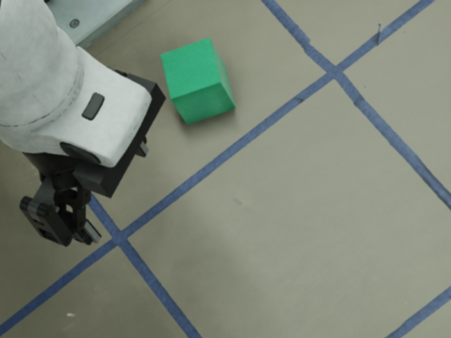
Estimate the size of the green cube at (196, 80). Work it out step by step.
Physical size ≈ 6.9 cm
Edge pixels: (185, 45), (209, 117)
Apparent size = sqrt((209 - 185)^2 + (117 - 45)^2) = 76 px
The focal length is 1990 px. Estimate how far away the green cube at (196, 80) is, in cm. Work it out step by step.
Depth = focal length * physical size / apparent size = 1990 * 6.9 / 76 = 180.7 cm
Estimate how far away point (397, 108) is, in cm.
173.5
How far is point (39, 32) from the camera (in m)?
1.403
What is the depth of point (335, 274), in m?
1.690
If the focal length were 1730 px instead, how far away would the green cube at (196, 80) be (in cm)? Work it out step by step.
Depth = focal length * physical size / apparent size = 1730 * 6.9 / 76 = 157.1 cm
